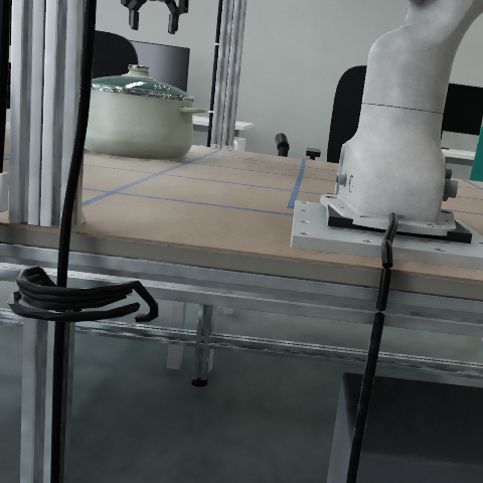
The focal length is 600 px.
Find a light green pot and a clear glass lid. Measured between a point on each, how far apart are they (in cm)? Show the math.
Light green pot: pixel (158, 122), depth ~ 122.5 cm
Clear glass lid: pixel (137, 85), depth ~ 121.3 cm
Gap in the image plane ~ 8.3 cm
Depth gap = 122.5 - 121.3 = 1.2 cm
Distance = sqrt(gap in the image plane**2 + depth gap**2) = sqrt(8.3**2 + 1.2**2) = 8.4 cm
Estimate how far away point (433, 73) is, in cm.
75.3
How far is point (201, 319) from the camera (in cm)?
183.4
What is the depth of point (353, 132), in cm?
274.9
